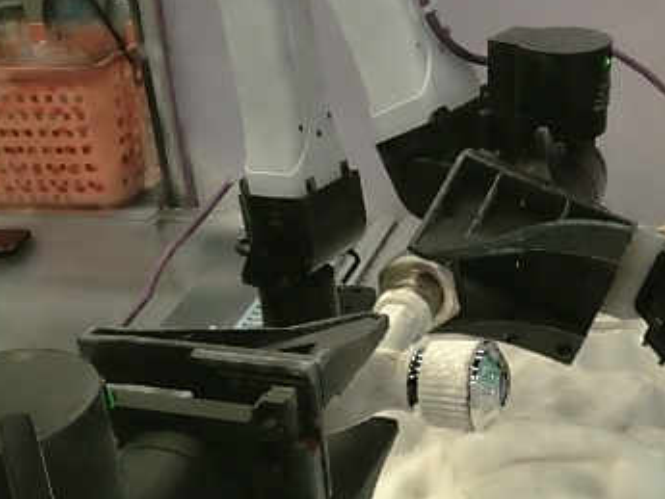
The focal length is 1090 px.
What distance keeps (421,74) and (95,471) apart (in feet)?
1.44

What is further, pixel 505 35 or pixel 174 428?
pixel 505 35

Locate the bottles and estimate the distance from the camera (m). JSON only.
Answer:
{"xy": [2, 33], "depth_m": 1.242}

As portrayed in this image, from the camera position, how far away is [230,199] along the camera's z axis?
1.23 metres

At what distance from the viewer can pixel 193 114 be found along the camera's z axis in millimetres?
1195

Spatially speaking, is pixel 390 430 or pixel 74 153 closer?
pixel 390 430

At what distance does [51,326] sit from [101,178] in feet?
0.83

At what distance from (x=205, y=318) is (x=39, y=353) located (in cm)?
66.0

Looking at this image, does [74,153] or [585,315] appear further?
[74,153]

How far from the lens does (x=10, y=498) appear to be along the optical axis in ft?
0.92

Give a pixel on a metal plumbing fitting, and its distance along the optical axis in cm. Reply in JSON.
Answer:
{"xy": [436, 289], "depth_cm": 52.5}

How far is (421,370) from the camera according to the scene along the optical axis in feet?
1.47

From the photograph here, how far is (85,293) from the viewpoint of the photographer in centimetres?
105.1

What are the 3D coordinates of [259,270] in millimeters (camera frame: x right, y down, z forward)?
(-55, 16, 823)

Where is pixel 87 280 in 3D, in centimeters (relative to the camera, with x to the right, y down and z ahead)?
(-23.9, 3.1, 107.9)

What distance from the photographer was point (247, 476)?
15.36 inches

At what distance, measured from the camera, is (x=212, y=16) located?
113.9 cm

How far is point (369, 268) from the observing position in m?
1.07

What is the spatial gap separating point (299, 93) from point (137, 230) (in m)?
0.46
